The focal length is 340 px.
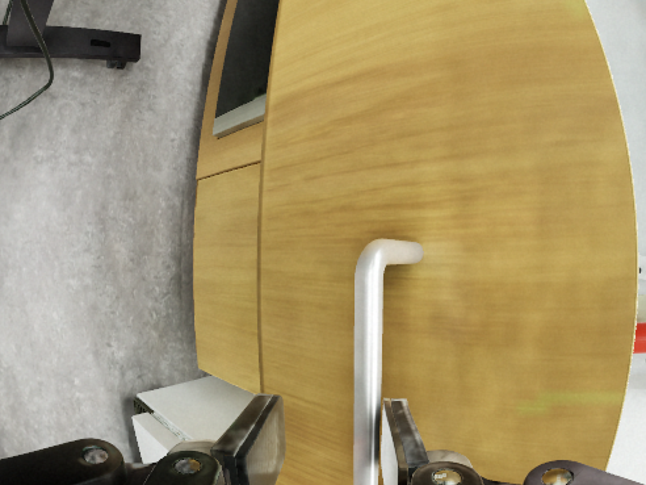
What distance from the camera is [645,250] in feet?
2.011

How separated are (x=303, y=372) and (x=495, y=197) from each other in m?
0.105

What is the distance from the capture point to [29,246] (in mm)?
523

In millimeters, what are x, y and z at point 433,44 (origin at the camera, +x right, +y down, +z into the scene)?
(41, -76, 107)

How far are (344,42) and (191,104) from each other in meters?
0.874

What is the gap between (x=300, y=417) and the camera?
0.140m

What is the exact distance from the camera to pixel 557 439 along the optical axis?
0.075m

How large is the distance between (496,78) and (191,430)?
721 millimetres

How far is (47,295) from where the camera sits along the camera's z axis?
55.4 centimetres

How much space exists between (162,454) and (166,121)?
0.784 meters

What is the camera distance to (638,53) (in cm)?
57.7

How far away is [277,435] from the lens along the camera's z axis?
8.0cm

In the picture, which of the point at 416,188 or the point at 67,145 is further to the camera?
the point at 67,145

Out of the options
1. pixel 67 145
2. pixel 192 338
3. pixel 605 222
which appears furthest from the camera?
pixel 192 338

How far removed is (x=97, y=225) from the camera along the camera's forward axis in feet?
2.162

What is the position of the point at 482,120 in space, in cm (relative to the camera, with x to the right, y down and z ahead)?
(5.2, -4.0, 9.6)

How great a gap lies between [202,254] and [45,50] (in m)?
0.553

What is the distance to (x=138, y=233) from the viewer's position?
2.448ft

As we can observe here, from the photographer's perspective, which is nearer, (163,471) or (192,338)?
(163,471)

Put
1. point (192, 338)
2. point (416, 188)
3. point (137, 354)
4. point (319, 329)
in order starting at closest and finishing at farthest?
point (416, 188) < point (319, 329) < point (137, 354) < point (192, 338)

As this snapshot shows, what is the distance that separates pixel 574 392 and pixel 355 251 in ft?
0.301

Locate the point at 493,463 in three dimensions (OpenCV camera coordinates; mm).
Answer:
(56, 77, 87)

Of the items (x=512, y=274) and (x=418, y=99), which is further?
(x=418, y=99)
